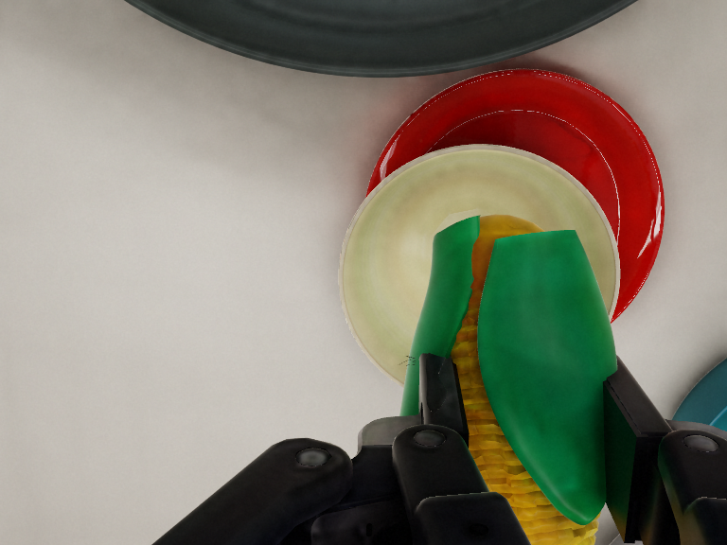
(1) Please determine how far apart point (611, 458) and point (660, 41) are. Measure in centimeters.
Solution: About 15.2cm
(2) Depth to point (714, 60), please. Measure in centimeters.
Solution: About 24.3cm
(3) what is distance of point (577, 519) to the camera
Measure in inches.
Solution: About 5.8in
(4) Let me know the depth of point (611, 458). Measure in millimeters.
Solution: About 144mm
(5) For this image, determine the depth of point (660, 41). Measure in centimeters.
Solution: About 24.2cm
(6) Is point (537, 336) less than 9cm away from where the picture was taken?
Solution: No
